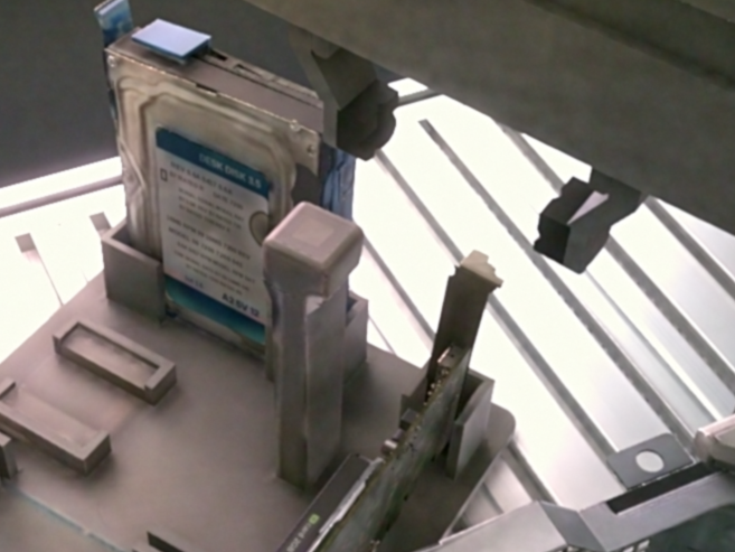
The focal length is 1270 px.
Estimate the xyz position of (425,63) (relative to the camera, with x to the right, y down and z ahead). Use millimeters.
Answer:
(14, -52, 310)

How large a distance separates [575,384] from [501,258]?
8.9 centimetres

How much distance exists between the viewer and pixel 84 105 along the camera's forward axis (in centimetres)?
205.5

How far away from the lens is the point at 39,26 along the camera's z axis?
2.201 metres

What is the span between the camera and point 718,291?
65.9 centimetres

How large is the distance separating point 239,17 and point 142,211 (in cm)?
173.4

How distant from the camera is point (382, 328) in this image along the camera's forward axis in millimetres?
629

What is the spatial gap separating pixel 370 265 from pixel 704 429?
31.4cm

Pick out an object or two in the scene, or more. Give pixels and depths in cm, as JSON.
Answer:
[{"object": "open computer case", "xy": [722, 541], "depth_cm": 40.7}]

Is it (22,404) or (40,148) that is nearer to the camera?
(22,404)

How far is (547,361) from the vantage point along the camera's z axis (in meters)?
0.620

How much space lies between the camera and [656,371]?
619mm

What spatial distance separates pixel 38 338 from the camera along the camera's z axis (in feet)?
1.975

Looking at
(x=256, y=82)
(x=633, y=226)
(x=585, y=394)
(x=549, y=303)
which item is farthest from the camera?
(x=633, y=226)

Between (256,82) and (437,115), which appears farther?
(437,115)

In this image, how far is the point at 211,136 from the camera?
20.30 inches

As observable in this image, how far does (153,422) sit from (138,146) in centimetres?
12.5

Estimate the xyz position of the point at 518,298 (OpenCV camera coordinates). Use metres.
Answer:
(0.077, 0.011, 0.648)
